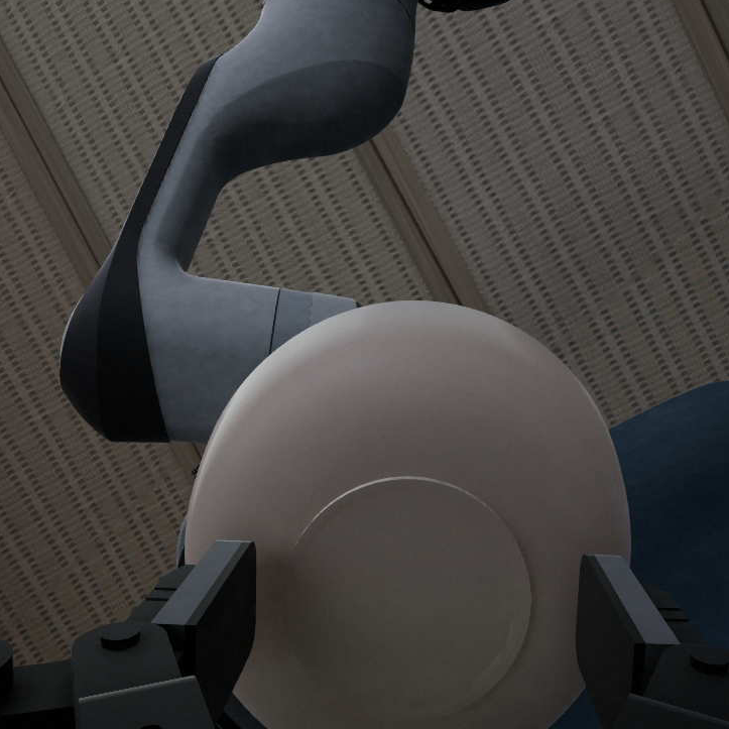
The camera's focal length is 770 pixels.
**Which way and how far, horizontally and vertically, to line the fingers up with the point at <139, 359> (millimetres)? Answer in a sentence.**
Jog 147 millimetres to the left and 13 millimetres up.

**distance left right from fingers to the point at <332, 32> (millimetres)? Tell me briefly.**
About 60 millimetres to the left.

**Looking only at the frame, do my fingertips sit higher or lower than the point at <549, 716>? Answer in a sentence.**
In the frame, the fingertips appear higher than the point at <549, 716>.

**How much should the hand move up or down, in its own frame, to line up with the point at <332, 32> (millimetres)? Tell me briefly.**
Looks like 207 millimetres up.

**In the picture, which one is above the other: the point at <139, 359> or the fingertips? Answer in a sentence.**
The point at <139, 359> appears above the fingertips in the picture.

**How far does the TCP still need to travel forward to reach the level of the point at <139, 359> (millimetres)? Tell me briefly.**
Something like 254 millimetres.

